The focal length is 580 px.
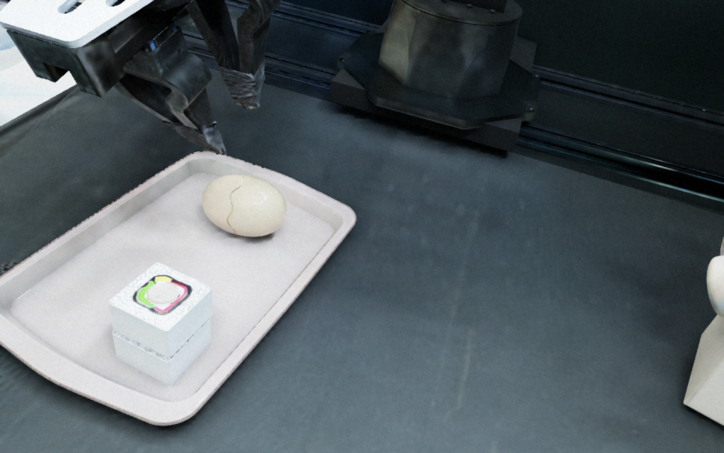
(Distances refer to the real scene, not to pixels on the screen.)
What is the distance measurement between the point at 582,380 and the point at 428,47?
324mm

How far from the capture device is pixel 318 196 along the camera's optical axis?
1.467 feet

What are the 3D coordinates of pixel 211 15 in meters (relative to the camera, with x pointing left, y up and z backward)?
(0.083, 0.115, -0.319)

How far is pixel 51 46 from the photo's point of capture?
21.7 centimetres

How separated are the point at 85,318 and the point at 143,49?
16.9 centimetres

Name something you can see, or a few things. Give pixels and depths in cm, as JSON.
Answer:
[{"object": "toy sushi roll", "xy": [160, 307], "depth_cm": 29.5}]

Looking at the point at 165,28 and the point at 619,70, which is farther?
the point at 619,70

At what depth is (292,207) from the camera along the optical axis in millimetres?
447

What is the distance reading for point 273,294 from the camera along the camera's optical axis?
1.226 feet

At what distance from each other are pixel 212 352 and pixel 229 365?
22 millimetres

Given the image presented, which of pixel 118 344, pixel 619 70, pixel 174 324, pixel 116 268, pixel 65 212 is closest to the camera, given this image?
pixel 174 324

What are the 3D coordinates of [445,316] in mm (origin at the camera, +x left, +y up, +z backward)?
(-55, -59, -384)

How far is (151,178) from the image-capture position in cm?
43.4

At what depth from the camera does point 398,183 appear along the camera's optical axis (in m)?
0.500

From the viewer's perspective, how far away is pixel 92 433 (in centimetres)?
28.6

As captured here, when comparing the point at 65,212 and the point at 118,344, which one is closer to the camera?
the point at 118,344

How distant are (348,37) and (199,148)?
0.326 meters

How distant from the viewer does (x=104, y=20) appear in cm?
21.7
